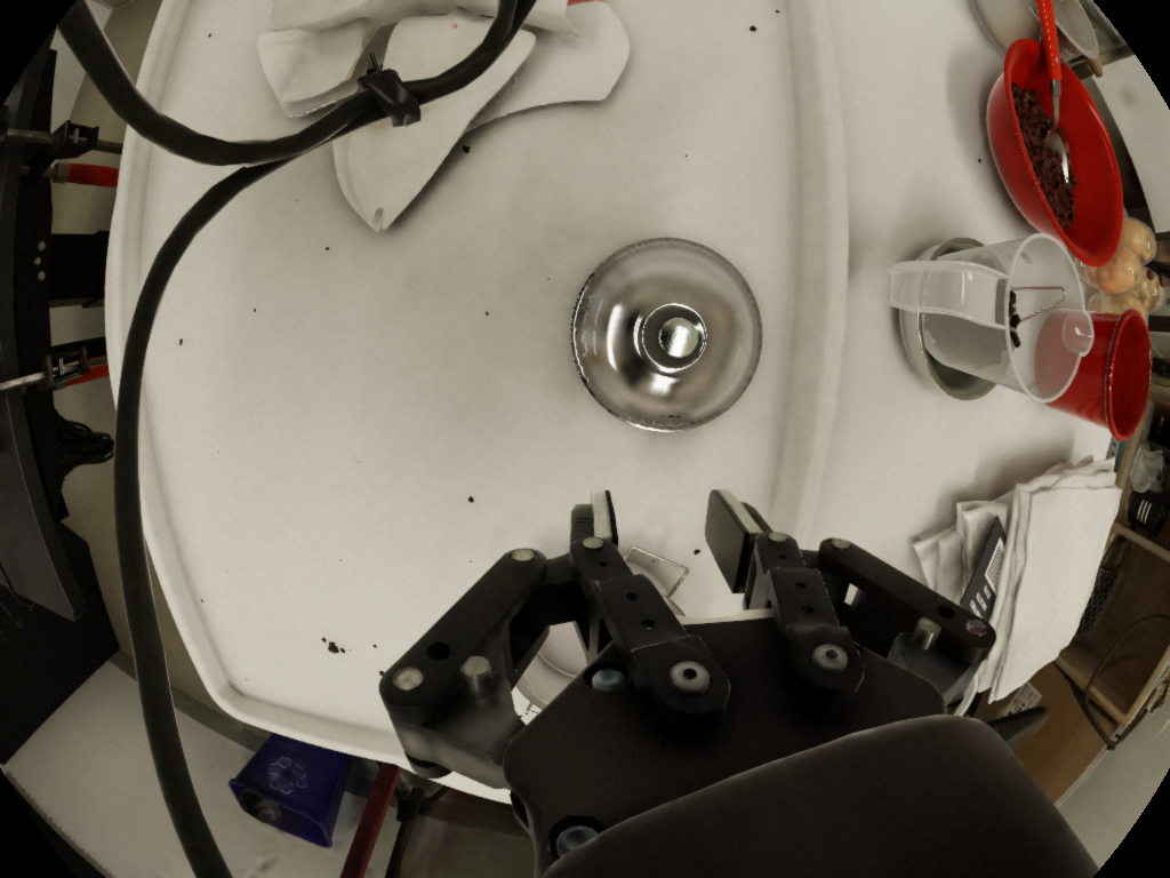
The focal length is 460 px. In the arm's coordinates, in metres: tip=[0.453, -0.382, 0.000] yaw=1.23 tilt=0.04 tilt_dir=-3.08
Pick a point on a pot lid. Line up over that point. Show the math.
Pot lid: at (628, 324)
Going straight down, the gripper lands at: (636, 457)
Offset right in the image: about -0.007 m
Offset up in the image: about 0.068 m
Image right, in the arm's axes = (cos(yaw), sin(yaw)) = (cos(1.23), sin(1.23)) = (0.334, 0.942)
Image up, in the arm's axes = (-sin(yaw), cos(yaw)) = (-0.942, 0.334)
Move = offset right * image right + offset up * image up = -0.007 * (0.334, 0.942) + 0.068 * (-0.942, 0.334) = (-0.066, 0.016) m
Target = tip + move = (0.453, -0.382) + (-0.066, 0.016) = (0.387, -0.366) m
Distance to move = sqrt((-0.066)^2 + 0.016^2) = 0.068 m
Lined up before the move (within 0.02 m)? 0.068 >= 0.02, so no
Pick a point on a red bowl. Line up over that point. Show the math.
Red bowl: at (1040, 216)
Going straight down, the gripper lands at: (636, 457)
Offset right in the image: about 0.262 m
Offset up in the image: about 0.165 m
Image right, in the arm's axes = (cos(yaw), sin(yaw)) = (cos(1.23), sin(1.23)) = (0.334, 0.942)
Image up, in the arm's axes = (-sin(yaw), cos(yaw)) = (-0.942, 0.334)
Move = offset right * image right + offset up * image up = 0.262 * (0.334, 0.942) + 0.165 * (-0.942, 0.334) = (-0.068, 0.302) m
Target = tip + move = (0.453, -0.382) + (-0.068, 0.302) = (0.385, -0.080) m
Distance to move = sqrt((-0.068)^2 + 0.302^2) = 0.310 m
Lined up before the move (within 0.02 m)? 0.310 >= 0.02, so no
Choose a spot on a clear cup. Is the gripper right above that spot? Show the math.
Clear cup: at (955, 325)
Going straight down, the gripper lands at: (636, 457)
Offset right in the image: about 0.161 m
Offset up in the image: about 0.081 m
Image right, in the arm's axes = (cos(yaw), sin(yaw)) = (cos(1.23), sin(1.23)) = (0.334, 0.942)
Image up, in the arm's axes = (-sin(yaw), cos(yaw)) = (-0.942, 0.334)
Move = offset right * image right + offset up * image up = 0.161 * (0.334, 0.942) + 0.081 * (-0.942, 0.334) = (-0.023, 0.179) m
Target = tip + move = (0.453, -0.382) + (-0.023, 0.179) = (0.430, -0.203) m
Distance to move = sqrt((-0.023)^2 + 0.179^2) = 0.180 m
Lined up (within 0.02 m)? 0.180 >= 0.02, so no
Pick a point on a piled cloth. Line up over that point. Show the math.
Piled cloth: at (1090, 471)
Going straight down, the gripper lands at: (636, 457)
Offset right in the image: about 0.352 m
Offset up in the image: about -0.002 m
Image right, in the arm's axes = (cos(yaw), sin(yaw)) = (cos(1.23), sin(1.23)) = (0.334, 0.942)
Image up, in the arm's axes = (-sin(yaw), cos(yaw)) = (-0.942, 0.334)
Move = offset right * image right + offset up * image up = 0.352 * (0.334, 0.942) + (-0.002) * (-0.942, 0.334) = (0.119, 0.331) m
Target = tip + move = (0.453, -0.382) + (0.119, 0.331) = (0.572, -0.051) m
Distance to move = sqrt(0.119^2 + 0.331^2) = 0.352 m
Lined up before the move (within 0.02 m)? 0.352 >= 0.02, so no
